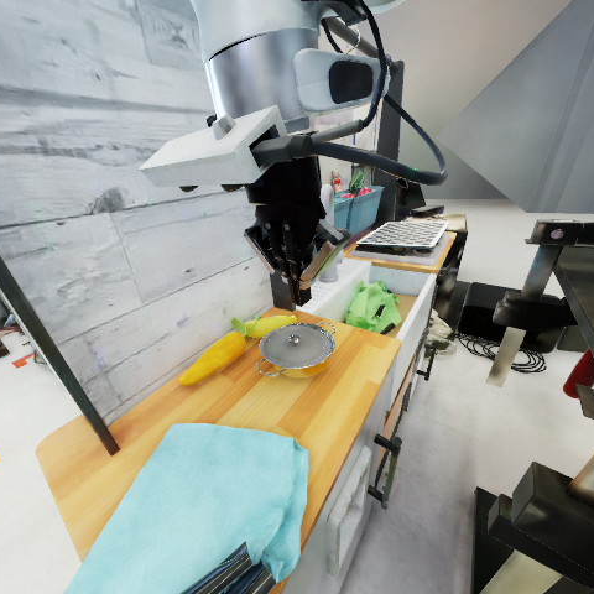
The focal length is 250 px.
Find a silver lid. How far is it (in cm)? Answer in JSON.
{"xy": [293, 348], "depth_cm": 34.3}
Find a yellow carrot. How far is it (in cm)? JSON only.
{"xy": [208, 366], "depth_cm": 34.5}
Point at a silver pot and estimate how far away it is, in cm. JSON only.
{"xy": [288, 371], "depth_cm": 32.7}
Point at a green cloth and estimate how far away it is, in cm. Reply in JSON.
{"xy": [368, 312], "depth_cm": 58.4}
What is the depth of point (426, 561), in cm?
57.2
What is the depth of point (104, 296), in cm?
27.2
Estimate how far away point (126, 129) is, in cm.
25.7
